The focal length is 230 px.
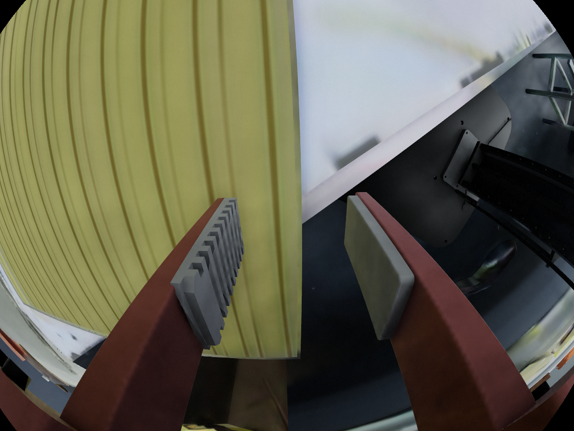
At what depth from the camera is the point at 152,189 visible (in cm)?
9.6

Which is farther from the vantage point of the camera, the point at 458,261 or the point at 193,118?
the point at 458,261

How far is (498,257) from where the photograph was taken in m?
1.01

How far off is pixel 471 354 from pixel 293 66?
0.10m

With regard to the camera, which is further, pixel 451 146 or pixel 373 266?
pixel 451 146

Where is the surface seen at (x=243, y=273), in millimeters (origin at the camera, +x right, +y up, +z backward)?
(-22, -30, -116)

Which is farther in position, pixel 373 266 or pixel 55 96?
pixel 55 96

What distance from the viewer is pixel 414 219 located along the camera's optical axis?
2.020 feet

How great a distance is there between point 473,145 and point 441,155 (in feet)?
0.41

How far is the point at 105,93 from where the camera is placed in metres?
0.07

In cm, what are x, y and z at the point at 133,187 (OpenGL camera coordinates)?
(-7.5, 1.4, -9.5)

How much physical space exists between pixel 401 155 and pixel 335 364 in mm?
1568

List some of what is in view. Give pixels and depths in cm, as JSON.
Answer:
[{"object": "dark elongated blob", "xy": [477, 285], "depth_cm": 107.1}]

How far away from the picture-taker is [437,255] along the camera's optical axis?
105.0 centimetres

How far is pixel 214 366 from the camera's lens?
95.1 cm

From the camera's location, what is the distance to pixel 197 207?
0.330 ft

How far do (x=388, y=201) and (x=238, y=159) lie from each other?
58.1 centimetres

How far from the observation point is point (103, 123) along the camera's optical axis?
0.08m
